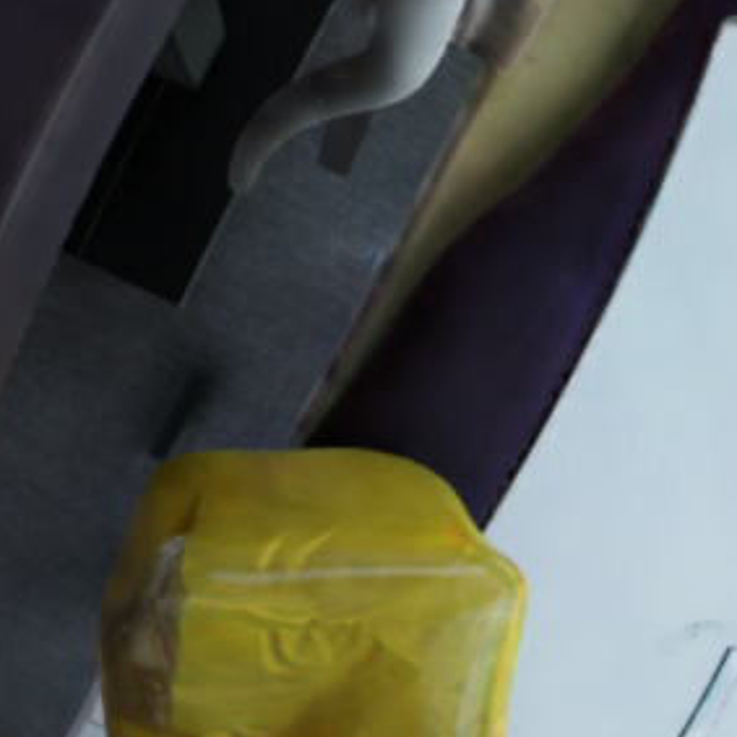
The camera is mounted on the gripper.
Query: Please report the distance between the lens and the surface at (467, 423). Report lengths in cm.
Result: Its depth is about 13.6cm.
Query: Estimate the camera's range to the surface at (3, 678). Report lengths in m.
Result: The depth is 0.842m.
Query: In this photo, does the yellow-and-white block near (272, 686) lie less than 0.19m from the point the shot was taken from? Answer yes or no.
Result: yes
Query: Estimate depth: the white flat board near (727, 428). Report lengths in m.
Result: The camera is 0.146m from the white flat board near (727, 428).
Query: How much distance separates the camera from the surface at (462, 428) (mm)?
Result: Roughly 136mm from the viewpoint.
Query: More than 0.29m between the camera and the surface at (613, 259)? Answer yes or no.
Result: no
